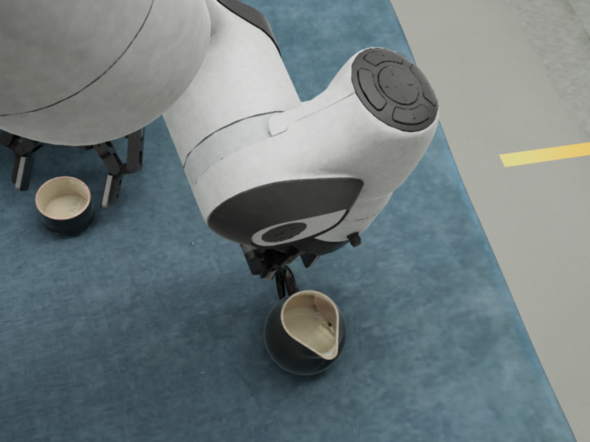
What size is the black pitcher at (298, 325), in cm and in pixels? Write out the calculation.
Actual size ≈ 8.8 cm
Opposite edges: (273, 359), (323, 293)
Size in the image = √((323 - 273)² + (359 - 293)²) = 83 px
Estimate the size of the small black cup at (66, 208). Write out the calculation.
Actual size ≈ 6.8 cm
Opposite edges: (56, 177), (75, 235)
Size in the image = √((75 - 56)² + (235 - 177)²) = 61 px
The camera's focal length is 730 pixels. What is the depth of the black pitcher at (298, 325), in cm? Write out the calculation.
Distance from the camera = focal length · actual size / size in the image = 730 · 8.8 / 83 = 77.4 cm
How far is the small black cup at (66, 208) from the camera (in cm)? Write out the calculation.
Distance from the camera = focal length · actual size / size in the image = 730 · 6.8 / 61 = 81.4 cm
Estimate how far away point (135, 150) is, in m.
0.818
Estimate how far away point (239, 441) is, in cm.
76.1
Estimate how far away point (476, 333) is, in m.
0.881
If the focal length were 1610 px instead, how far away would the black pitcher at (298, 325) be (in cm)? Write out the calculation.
Distance from the camera = focal length · actual size / size in the image = 1610 · 8.8 / 83 = 170.7 cm
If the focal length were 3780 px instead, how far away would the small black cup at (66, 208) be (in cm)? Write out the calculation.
Distance from the camera = focal length · actual size / size in the image = 3780 · 6.8 / 61 = 421.4 cm
